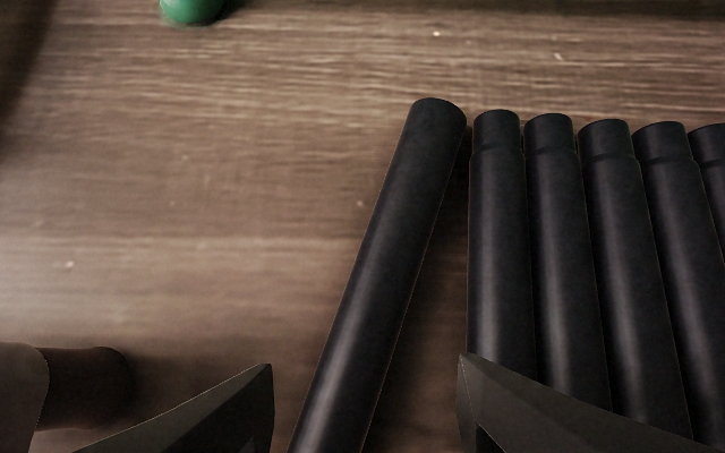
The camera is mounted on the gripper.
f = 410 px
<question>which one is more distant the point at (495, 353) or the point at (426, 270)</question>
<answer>The point at (426, 270)</answer>
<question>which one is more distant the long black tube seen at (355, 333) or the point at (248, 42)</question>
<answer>The point at (248, 42)</answer>
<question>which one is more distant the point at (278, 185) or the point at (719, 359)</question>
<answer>The point at (278, 185)</answer>
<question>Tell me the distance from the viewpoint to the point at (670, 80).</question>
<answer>19.5 centimetres</answer>
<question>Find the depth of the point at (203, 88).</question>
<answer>19.2 centimetres</answer>
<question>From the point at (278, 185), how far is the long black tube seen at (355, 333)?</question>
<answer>7.6 centimetres</answer>
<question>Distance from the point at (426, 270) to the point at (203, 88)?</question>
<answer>13.2 centimetres</answer>
